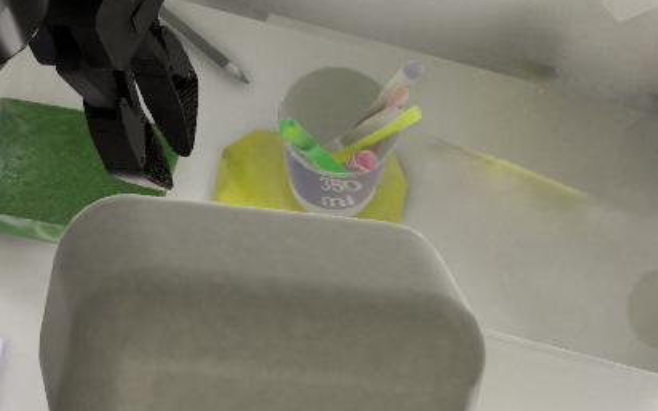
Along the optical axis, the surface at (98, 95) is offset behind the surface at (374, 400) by 0.53 m.
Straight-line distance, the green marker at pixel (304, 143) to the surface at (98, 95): 0.23 m.
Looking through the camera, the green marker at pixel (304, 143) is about 1.52 m away.
